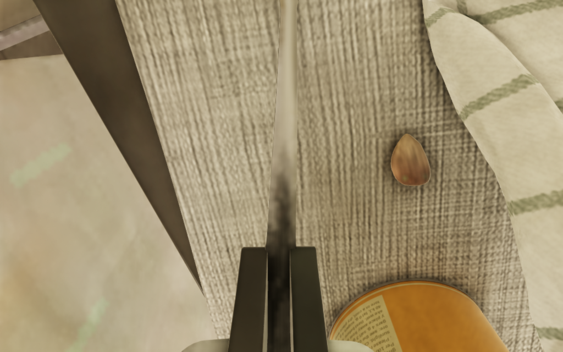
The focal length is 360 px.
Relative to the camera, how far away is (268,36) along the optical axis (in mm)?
139

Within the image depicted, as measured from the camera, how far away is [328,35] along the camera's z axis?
0.139 m

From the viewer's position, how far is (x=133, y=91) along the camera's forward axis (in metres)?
0.150

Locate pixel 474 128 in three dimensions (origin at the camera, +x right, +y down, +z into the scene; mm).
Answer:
(64, -16, 119)

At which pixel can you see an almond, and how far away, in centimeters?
(404, 170), 15.0 centimeters

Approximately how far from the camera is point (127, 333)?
29.8cm

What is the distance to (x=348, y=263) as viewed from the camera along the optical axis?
0.178 meters

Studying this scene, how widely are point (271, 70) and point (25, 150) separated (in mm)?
211

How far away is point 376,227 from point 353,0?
0.099 metres

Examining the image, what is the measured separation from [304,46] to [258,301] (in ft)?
0.325

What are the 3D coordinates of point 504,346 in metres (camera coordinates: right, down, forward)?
(0.096, 0.074, 0.155)

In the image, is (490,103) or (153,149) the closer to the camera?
(490,103)

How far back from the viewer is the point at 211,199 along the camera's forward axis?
16.5cm

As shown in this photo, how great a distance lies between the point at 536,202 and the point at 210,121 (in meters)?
0.118

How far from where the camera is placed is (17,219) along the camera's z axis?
0.758 feet

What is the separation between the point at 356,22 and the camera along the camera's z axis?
13.7cm

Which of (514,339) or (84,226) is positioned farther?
(84,226)

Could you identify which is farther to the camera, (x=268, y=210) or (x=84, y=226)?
(x=84, y=226)
